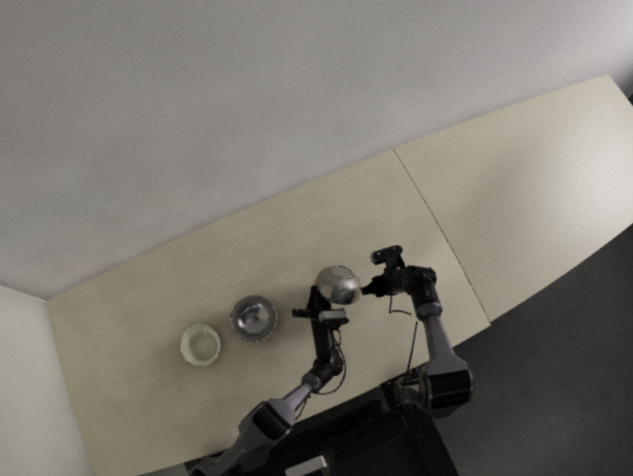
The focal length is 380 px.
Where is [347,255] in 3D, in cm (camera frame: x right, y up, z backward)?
(9.8, -5.4, -120.2)

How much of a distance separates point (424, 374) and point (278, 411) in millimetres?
343

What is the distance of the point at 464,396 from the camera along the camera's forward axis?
630 mm

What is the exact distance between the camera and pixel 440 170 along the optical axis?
1295mm

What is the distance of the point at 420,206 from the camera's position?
1.251 m

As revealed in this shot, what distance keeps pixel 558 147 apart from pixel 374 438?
1.311 meters

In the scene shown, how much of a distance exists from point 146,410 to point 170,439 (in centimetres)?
12.0

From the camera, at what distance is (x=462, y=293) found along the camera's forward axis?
3.774ft

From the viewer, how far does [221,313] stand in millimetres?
1148

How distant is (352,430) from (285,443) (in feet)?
2.130

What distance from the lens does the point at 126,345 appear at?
1.115 meters

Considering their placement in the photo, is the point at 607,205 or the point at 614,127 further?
the point at 614,127

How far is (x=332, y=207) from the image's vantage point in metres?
1.256

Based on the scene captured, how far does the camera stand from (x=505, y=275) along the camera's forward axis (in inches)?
45.83

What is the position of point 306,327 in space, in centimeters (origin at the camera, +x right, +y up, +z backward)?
(-3.1, -27.0, -113.0)

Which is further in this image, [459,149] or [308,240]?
[459,149]
